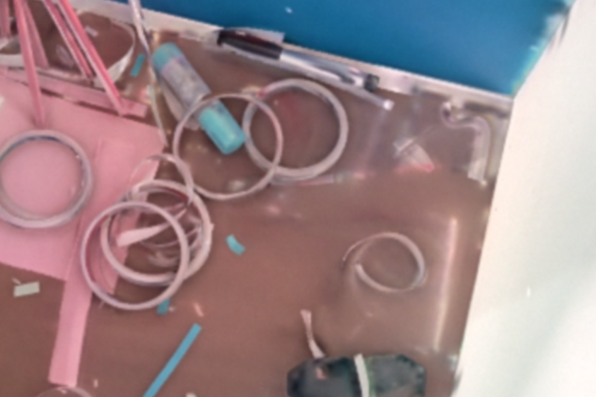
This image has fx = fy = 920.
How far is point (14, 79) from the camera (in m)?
0.80
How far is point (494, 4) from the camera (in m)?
0.68
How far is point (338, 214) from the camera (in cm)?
77.4
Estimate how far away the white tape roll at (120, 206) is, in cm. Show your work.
Actual span ≈ 8.8 cm
Opposite edges: (96, 294), (173, 217)
Span in the image = sqrt((173 - 96)^2 + (294 - 217)^2) = 109 px
Distance = focal length * actual span / span in the image = 920 * 8.8 / 109 = 74.3 cm
